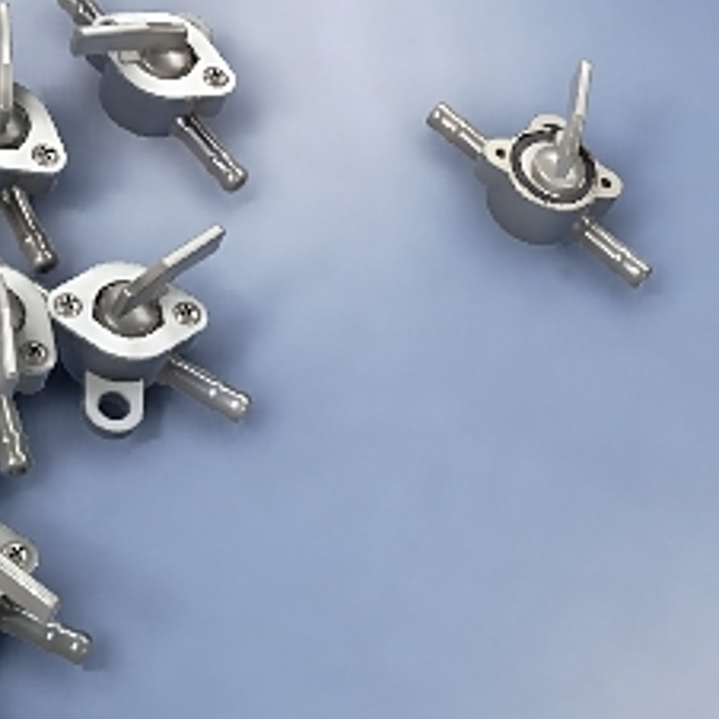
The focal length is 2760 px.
What's the distance between the point at x=20, y=660 and the point at x=249, y=399?
A) 3.4 centimetres B) 14.1 centimetres C) 6.9 centimetres D) 1.7 centimetres
C
distance camera the point at x=20, y=660
A) 80.9 centimetres B) 48.1 centimetres
B
Report the depth value at the point at x=103, y=256.
A) 53.5 centimetres B) 86.8 centimetres C) 32.9 centimetres
A
What's farther from the viewpoint: the point at x=42, y=685 or the point at x=691, y=160?
A) the point at x=42, y=685 B) the point at x=691, y=160
B
